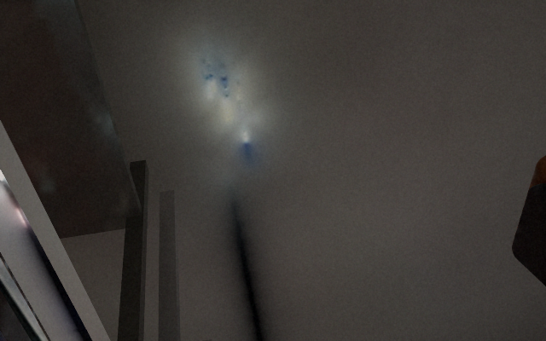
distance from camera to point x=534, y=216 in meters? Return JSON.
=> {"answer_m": 0.130}
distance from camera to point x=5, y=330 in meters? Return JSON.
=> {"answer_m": 0.468}
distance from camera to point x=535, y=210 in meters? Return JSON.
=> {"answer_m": 0.129}
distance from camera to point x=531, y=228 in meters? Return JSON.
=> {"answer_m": 0.132}
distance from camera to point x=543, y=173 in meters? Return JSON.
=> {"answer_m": 0.130}
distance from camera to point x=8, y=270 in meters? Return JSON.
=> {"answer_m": 0.419}
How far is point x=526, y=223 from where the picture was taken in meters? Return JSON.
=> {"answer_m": 0.133}
